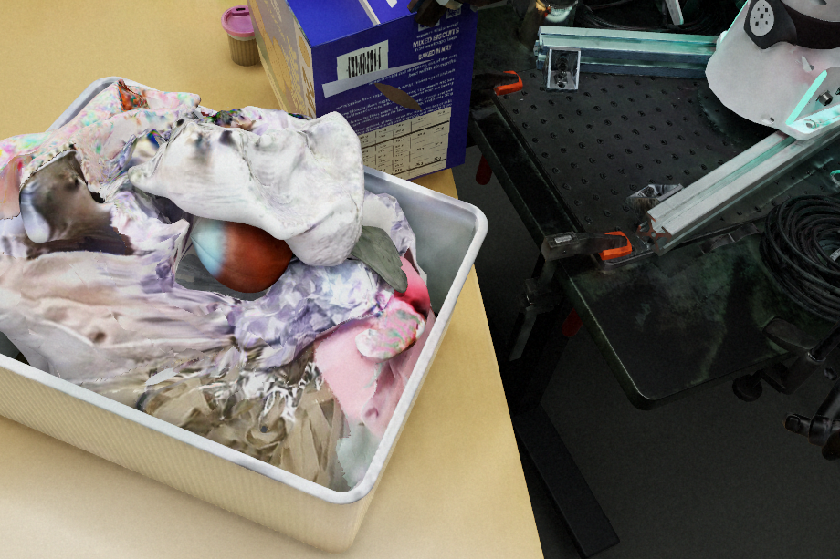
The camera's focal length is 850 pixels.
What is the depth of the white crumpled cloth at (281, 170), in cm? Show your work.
Real size ≈ 15.2 cm
Opposite edges: (180, 126), (363, 206)
Apparent size = √((363 - 180)² + (206 - 126)²) = 200 px
Depth = focal length · real size / apparent size = 850 · 15.2 / 200 = 64.6 cm
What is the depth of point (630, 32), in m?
1.089
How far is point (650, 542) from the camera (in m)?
1.546
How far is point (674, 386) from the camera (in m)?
0.859
